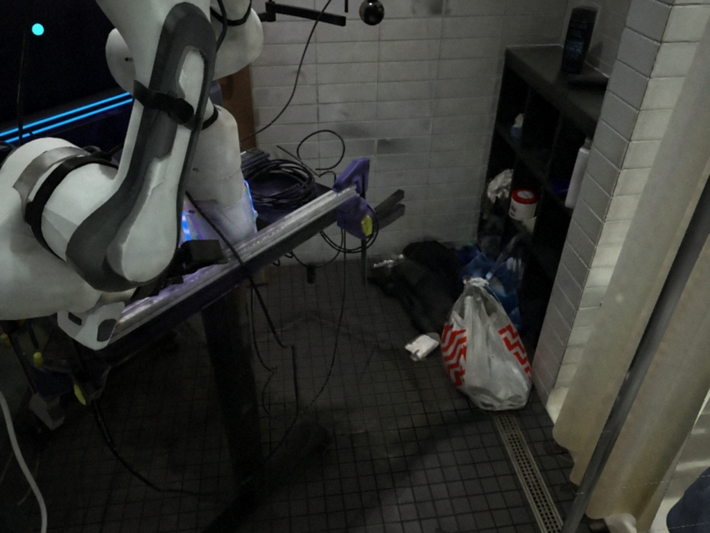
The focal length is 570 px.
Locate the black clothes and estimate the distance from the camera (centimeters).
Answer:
[433, 314], 219.5 centimeters

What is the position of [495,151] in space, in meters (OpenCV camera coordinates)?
(0.578, -0.473, 2.347)

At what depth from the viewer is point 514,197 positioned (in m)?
2.117

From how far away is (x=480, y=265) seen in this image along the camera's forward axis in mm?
2158

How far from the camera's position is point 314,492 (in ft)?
5.384

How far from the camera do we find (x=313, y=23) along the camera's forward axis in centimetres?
198.4

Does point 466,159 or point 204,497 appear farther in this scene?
point 466,159

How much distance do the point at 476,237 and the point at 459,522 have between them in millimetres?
1343

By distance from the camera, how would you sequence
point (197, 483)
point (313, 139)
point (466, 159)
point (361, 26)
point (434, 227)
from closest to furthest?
point (197, 483) → point (361, 26) → point (313, 139) → point (466, 159) → point (434, 227)

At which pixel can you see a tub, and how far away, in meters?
(524, 208), 2.109 meters

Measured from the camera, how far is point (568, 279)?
168.1 cm

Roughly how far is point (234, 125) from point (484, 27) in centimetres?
149.6

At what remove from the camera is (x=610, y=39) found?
5.962 ft

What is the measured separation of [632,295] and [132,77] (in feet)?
3.835

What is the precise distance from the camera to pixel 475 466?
5.628ft

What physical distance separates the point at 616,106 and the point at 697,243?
1228 mm

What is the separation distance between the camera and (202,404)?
1897mm

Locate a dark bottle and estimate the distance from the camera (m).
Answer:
(577, 41), 1.801 m

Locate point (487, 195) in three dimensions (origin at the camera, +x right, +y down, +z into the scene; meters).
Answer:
(0.546, -0.294, 2.358)

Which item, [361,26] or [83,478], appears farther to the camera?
[361,26]
